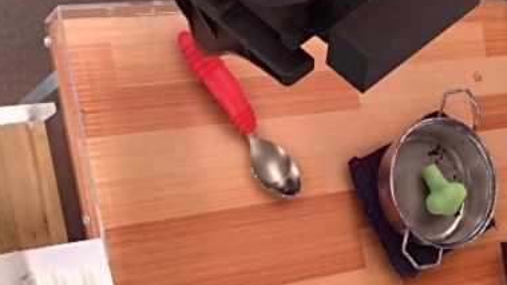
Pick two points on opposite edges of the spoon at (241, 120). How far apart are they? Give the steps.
True size: about 13.5 cm
Opposite edges: (182, 31), (292, 196)
Apparent size = sqrt((292 - 182)^2 + (196 - 31)^2) = 198 px
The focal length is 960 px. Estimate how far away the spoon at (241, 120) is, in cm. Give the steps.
Distance = focal length * true size / apparent size = 960 * 13.5 / 198 = 65.5 cm
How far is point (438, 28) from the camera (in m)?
0.48
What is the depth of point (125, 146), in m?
0.63
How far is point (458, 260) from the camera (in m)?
0.77
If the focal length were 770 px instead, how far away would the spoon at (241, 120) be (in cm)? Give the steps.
Distance = focal length * true size / apparent size = 770 * 13.5 / 198 = 52.5 cm
